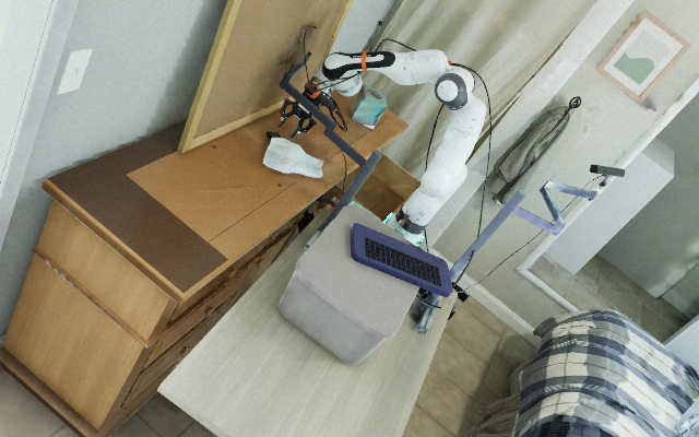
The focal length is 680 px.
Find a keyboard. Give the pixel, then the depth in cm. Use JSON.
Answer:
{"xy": [367, 240], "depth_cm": 217.2}

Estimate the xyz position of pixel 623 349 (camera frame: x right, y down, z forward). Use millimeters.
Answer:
(1241, 592, 3064)

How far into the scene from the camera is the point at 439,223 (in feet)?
12.996

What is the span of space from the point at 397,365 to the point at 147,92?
113.0 cm

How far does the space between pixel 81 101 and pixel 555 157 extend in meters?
2.572

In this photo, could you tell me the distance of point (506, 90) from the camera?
3411 mm

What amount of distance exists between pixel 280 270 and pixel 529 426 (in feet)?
4.252

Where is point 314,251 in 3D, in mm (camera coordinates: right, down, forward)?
(-107, 100, 2032)

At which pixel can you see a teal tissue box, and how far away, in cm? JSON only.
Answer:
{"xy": [368, 104], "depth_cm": 290.0}

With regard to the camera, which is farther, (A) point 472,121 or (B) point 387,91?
(B) point 387,91

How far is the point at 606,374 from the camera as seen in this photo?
2861 millimetres

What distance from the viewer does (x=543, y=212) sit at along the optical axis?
12.194 ft

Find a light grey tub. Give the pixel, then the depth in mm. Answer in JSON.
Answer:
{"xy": [352, 288], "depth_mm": 1995}

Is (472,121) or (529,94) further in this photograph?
(529,94)

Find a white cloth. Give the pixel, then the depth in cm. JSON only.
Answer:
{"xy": [283, 161], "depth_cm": 237.5}

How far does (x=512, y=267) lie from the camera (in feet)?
12.833

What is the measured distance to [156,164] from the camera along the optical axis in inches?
80.98

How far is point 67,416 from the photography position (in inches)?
86.52

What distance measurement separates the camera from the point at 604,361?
294.8cm

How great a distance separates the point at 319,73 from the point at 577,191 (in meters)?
1.013
